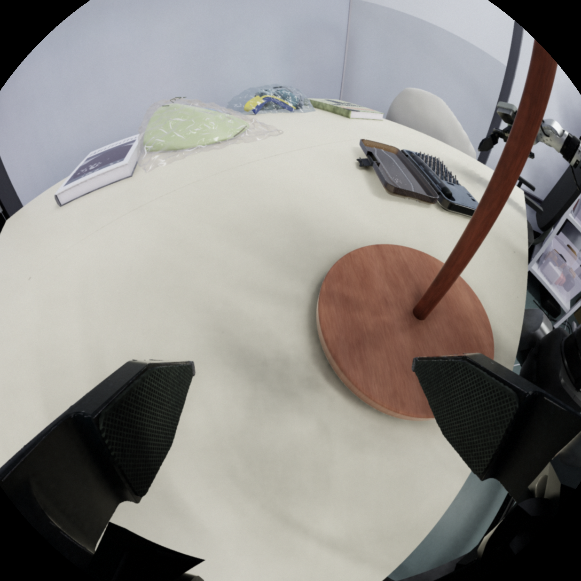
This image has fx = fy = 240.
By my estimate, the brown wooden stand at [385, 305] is 15 cm from the camera.
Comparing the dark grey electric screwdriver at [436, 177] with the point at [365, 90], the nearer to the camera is the dark grey electric screwdriver at [436, 177].
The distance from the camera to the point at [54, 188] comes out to 33 cm.
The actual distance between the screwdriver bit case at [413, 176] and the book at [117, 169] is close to 47 cm.
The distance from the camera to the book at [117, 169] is 28 cm.
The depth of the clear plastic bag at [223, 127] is 36 cm.
